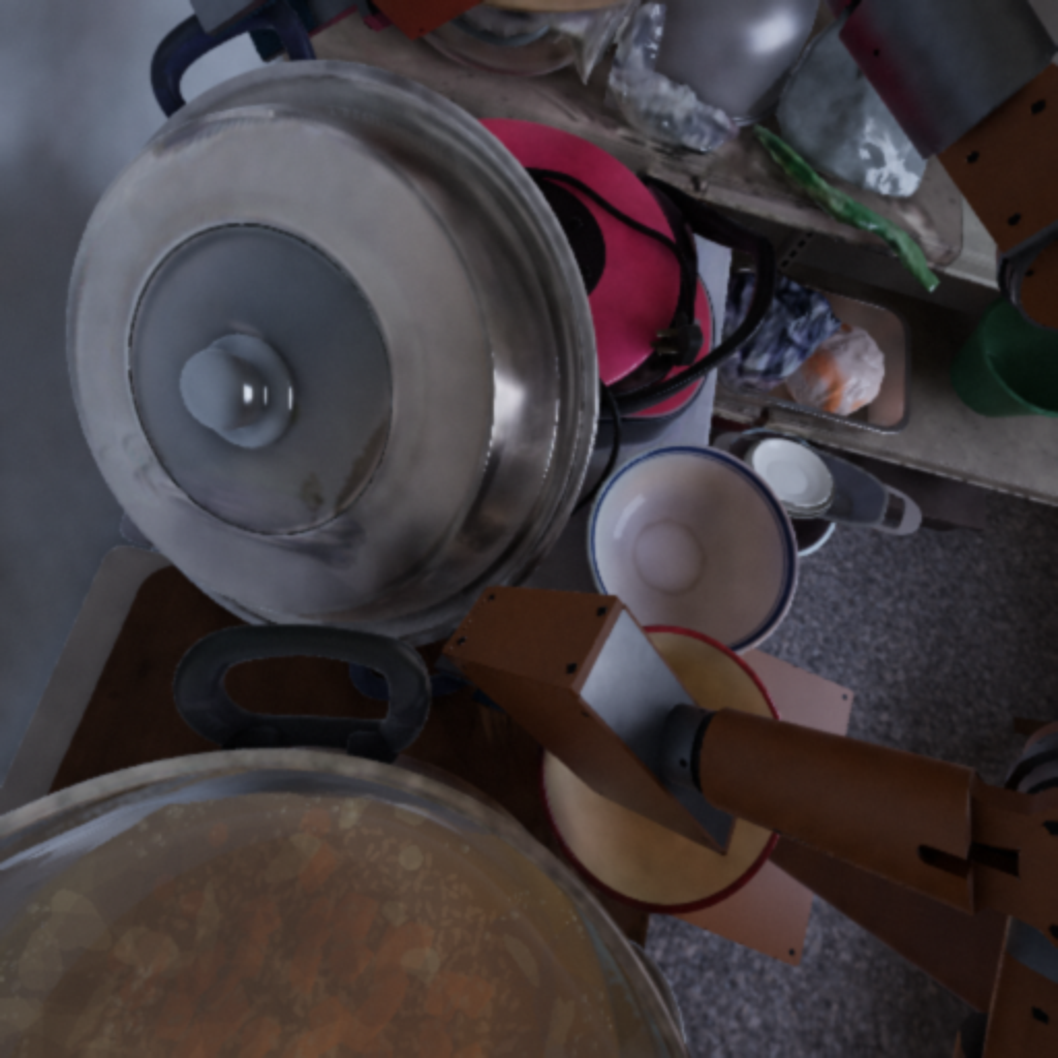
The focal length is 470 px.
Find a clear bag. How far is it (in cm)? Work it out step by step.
Pixel: (711, 129)
Edges: (610, 76), (725, 142)
Size in the image = √((725 - 610)² + (142 - 76)²) = 133 px
True size ≈ 16.3 cm
Depth = focal length × true size / size in the image = 470 × 16.3 / 133 = 57.6 cm
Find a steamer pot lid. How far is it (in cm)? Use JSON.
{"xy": [368, 323], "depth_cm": 23.3}
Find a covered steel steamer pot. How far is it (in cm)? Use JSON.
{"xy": [166, 94], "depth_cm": 28.8}
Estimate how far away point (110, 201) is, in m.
0.250
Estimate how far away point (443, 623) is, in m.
0.332
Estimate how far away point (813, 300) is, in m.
0.850
